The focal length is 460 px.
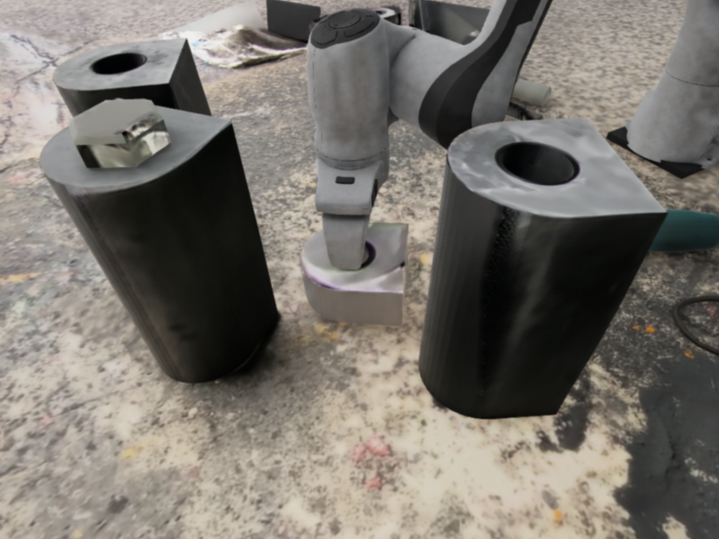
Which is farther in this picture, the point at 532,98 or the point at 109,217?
the point at 532,98

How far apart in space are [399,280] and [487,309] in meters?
0.187

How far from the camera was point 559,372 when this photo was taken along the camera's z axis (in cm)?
45.5

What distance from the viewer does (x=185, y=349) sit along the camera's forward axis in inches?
20.50

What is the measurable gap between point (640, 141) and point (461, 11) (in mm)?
769

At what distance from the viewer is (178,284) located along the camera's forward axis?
0.456 m

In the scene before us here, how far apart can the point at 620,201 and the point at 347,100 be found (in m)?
0.268

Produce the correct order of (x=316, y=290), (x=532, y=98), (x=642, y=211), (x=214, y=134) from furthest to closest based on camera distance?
1. (x=532, y=98)
2. (x=316, y=290)
3. (x=214, y=134)
4. (x=642, y=211)

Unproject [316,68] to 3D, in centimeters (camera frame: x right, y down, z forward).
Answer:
(-4.2, -19.8, 45.5)

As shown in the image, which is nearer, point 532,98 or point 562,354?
point 562,354

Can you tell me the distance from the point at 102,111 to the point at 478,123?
34.7cm

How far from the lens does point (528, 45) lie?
1.543ft

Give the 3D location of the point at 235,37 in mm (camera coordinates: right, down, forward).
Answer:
(-370, -693, 1376)

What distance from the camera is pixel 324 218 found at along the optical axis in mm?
522

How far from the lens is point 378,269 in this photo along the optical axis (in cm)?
58.7

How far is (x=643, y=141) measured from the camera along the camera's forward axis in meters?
0.867

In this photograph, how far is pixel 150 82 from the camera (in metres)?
0.506
